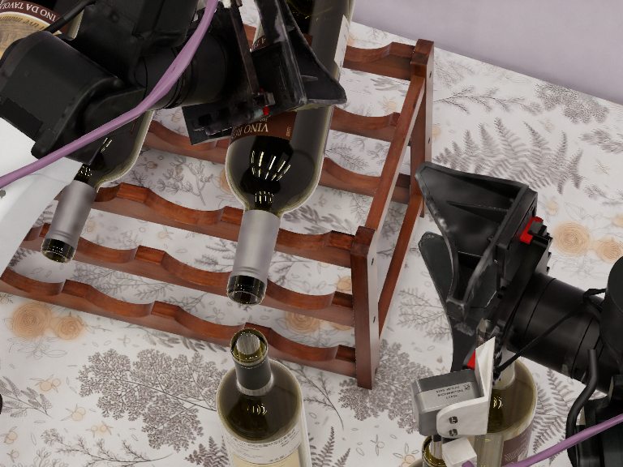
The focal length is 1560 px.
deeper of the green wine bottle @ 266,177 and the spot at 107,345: spot at 107,345
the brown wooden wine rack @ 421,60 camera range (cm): 140.9
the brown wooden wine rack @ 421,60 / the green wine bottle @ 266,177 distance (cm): 28.4
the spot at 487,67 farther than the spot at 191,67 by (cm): 59.8
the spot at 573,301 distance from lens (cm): 102.0
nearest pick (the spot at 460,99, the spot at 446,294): spot at 446,294
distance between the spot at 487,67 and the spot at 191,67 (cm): 66.4
